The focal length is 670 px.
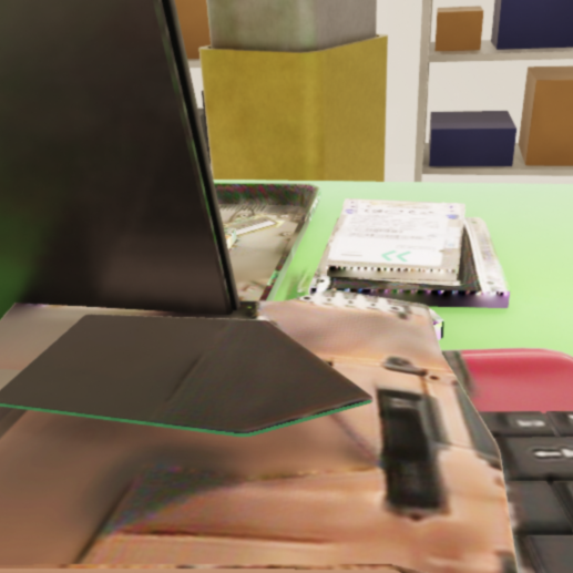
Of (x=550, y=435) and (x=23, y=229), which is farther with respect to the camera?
(x=23, y=229)

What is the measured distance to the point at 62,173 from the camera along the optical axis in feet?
0.66

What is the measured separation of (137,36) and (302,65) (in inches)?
17.60

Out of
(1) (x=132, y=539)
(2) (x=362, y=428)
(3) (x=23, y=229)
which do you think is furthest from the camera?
(3) (x=23, y=229)

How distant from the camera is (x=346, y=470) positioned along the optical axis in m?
0.15

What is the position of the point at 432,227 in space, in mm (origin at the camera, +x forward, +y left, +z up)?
(350, -76, 30)

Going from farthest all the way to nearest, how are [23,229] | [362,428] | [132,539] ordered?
[23,229] > [362,428] > [132,539]

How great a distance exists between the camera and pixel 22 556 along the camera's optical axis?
5.16 inches

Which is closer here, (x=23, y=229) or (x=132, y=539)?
(x=132, y=539)

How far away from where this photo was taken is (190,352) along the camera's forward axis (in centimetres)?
19.0

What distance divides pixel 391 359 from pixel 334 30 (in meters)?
0.48

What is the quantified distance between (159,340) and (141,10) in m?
0.09

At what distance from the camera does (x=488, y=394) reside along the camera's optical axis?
0.655 feet

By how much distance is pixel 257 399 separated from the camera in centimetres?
16.4

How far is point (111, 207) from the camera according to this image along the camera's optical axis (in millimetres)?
208

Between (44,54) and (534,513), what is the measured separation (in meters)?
0.16

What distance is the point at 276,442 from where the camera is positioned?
0.533 ft

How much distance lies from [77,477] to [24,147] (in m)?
0.10

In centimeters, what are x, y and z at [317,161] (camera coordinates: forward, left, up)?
(62.8, -2.9, 11.5)

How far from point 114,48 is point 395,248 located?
7.44 inches

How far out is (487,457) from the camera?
15.8cm

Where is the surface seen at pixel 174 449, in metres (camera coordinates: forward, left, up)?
(0.162, 0.028, -0.040)
